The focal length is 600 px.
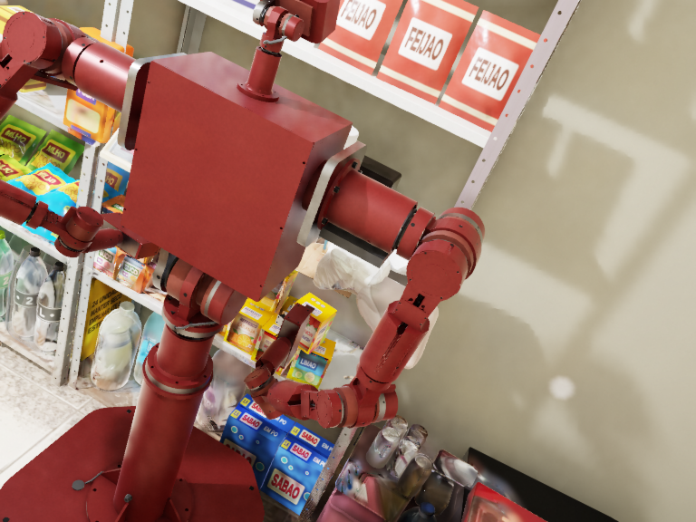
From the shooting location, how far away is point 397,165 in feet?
5.306

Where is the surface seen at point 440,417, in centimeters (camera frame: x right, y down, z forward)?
(29.2, 49.1, 188.2)

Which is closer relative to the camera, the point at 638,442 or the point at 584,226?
the point at 584,226

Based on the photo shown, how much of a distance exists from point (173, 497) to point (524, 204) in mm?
1164

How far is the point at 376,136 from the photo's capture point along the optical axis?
5.273 feet

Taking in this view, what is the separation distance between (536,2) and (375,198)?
76.0 centimetres

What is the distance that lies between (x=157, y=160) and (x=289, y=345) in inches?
22.91

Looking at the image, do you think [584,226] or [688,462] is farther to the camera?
[688,462]

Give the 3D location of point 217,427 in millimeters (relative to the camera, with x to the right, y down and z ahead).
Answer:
(-440, 559, 2011)

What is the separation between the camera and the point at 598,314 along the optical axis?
5.163 feet

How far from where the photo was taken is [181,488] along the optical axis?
154.8 cm

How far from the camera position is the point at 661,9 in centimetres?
127.3

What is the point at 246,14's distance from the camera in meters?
1.344

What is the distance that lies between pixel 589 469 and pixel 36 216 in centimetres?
161.0

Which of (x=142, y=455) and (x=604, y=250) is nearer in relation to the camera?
(x=142, y=455)

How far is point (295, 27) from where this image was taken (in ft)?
2.857

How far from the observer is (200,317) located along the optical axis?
114.9cm
